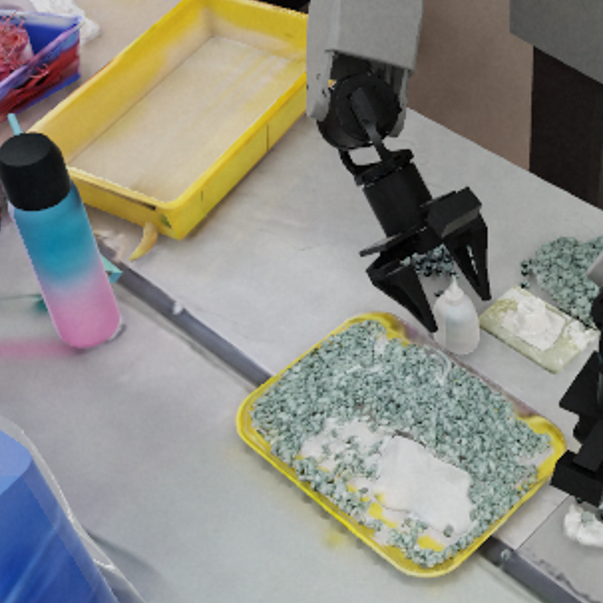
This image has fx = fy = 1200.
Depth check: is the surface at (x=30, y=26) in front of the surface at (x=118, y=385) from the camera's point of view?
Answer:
No.
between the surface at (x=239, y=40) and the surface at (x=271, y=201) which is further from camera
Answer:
The surface at (x=239, y=40).
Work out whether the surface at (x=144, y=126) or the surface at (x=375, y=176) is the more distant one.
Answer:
The surface at (x=144, y=126).
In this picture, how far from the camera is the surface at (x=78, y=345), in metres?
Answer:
1.25 meters.
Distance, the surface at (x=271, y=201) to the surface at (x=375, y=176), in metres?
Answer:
0.27 meters.
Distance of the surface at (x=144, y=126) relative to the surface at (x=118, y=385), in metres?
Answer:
0.41 meters.
